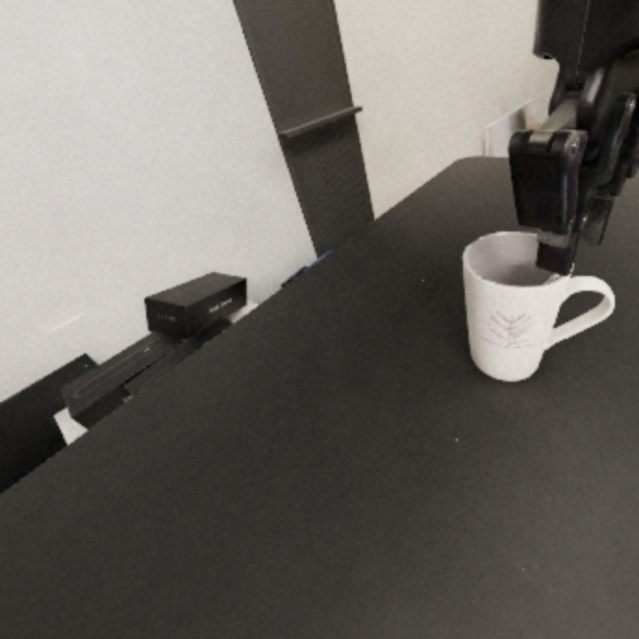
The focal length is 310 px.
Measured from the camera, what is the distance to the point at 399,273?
0.460 metres

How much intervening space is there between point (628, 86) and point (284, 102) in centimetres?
87.4

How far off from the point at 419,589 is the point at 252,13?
1.026 meters

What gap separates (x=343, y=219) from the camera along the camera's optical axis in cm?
108.9

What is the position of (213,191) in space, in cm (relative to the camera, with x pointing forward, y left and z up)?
(79.3, 24.9, 34.1)

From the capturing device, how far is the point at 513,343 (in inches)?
9.67

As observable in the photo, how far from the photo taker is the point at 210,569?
28.3 cm

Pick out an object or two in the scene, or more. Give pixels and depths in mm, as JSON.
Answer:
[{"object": "white mug", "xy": [497, 269], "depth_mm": 277}]

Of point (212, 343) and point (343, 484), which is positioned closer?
point (343, 484)

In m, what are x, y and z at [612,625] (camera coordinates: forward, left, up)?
(0.180, -0.172, -0.171)

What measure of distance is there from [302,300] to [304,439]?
0.698ft

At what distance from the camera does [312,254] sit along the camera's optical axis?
1.069m

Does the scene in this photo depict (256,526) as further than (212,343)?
No

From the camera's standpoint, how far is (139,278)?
792mm

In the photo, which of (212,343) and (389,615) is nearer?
(389,615)

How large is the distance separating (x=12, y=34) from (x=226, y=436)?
707mm

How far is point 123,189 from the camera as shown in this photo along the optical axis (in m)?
0.693

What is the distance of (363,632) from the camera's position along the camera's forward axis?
0.225 m
